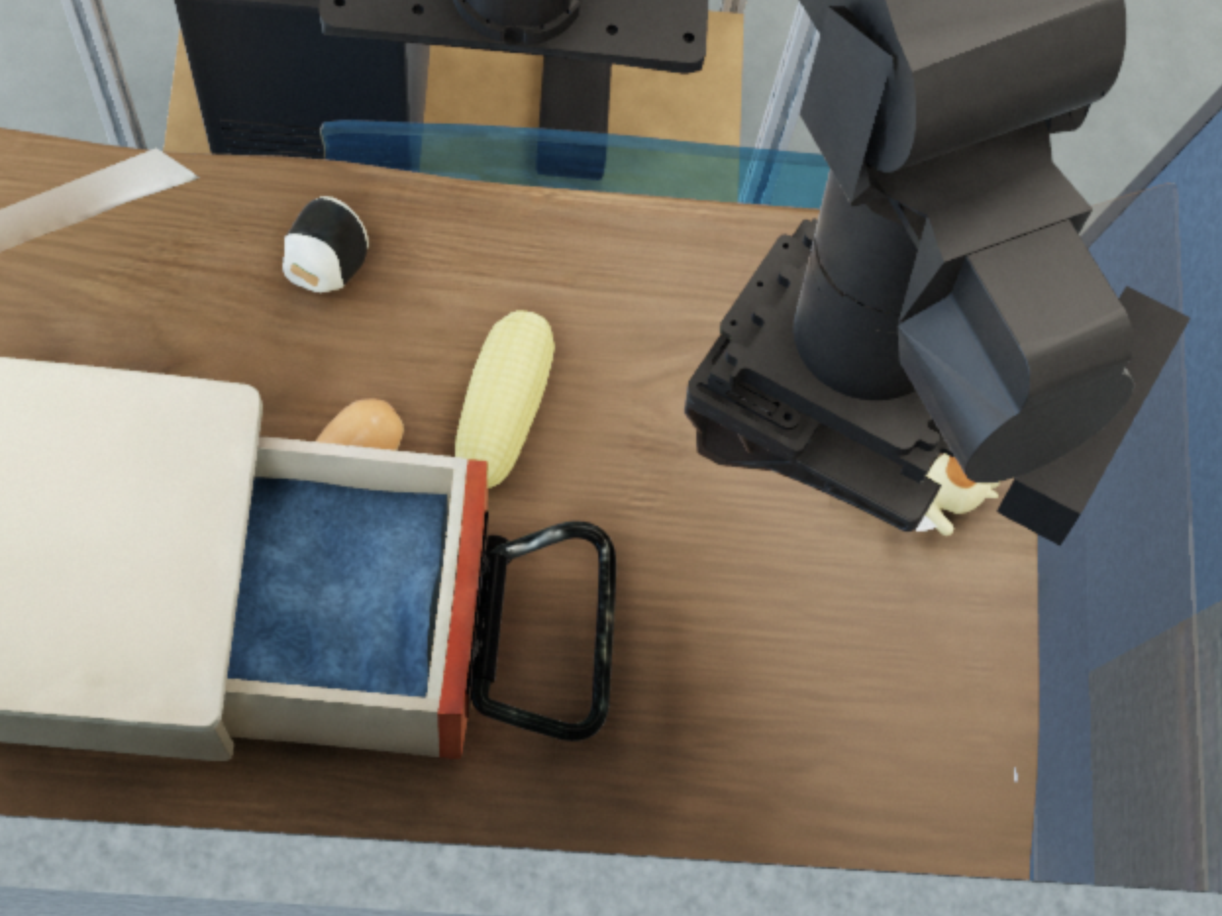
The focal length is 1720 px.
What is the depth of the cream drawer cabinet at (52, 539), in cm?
75.6
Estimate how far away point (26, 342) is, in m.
0.836
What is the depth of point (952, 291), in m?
0.516
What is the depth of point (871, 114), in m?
0.481
